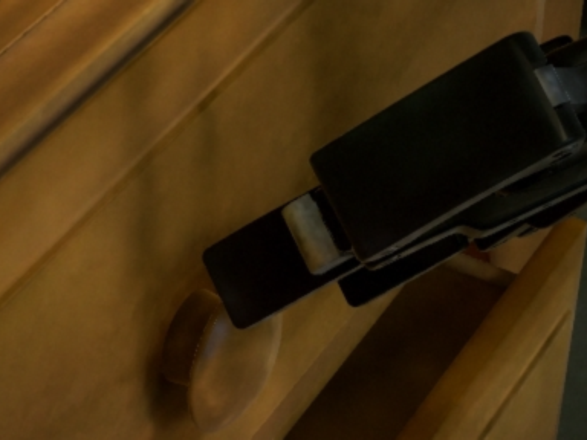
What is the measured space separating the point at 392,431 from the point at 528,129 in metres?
0.476

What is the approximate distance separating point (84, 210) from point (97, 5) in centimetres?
5.0

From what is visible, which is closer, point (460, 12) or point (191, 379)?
point (191, 379)

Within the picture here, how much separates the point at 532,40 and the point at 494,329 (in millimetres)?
340

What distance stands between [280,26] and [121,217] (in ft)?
0.271

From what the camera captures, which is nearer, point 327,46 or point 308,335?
point 327,46

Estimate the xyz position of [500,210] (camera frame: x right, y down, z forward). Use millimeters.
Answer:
(48, -2, 488)

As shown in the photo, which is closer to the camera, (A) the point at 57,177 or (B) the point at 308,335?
(A) the point at 57,177

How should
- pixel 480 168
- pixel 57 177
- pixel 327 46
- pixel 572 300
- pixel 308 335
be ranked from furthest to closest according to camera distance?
pixel 572 300 > pixel 308 335 > pixel 327 46 > pixel 57 177 > pixel 480 168

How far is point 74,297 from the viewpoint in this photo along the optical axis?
505 mm

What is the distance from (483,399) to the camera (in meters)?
0.768

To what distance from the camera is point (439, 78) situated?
45.4 cm

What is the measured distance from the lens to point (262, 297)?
50.4 centimetres

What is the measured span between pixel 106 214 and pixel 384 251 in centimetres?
7.7

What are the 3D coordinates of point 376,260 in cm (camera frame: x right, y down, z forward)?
(1.9, 0.9, 48.6)

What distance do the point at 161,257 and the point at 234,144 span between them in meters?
0.040

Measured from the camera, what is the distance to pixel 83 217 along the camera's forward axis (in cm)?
50.0

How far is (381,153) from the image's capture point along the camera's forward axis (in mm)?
461

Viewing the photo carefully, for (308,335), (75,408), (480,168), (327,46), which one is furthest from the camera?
(308,335)

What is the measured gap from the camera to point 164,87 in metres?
0.522

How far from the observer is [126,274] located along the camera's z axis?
526 millimetres

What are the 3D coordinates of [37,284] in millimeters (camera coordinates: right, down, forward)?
(-60, 15, 487)

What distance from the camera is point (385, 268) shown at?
1.874ft
